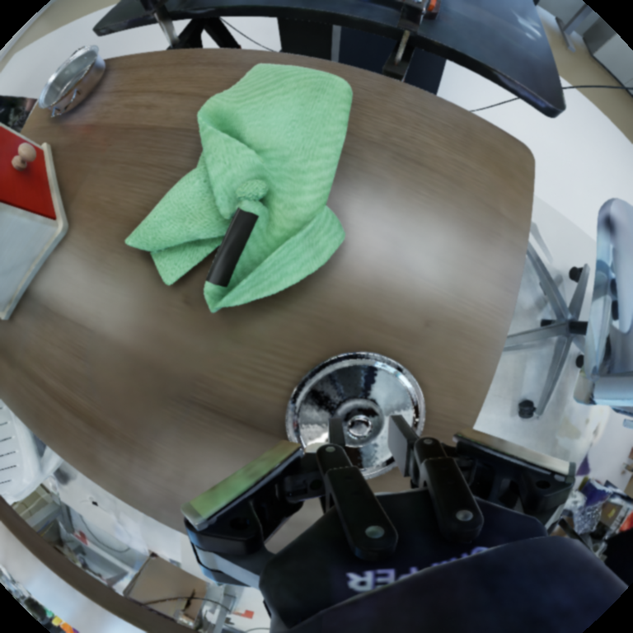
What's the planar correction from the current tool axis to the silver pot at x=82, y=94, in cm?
29.2 centimeters left, then 31.8 centimeters up
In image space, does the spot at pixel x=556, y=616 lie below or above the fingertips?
below
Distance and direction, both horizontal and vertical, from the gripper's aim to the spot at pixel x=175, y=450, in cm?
13.9 centimeters left, then 3.7 centimeters down
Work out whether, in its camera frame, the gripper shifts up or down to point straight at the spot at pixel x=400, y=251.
up
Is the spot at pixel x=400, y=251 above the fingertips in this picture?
yes
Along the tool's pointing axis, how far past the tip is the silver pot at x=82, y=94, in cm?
2.2 centimeters
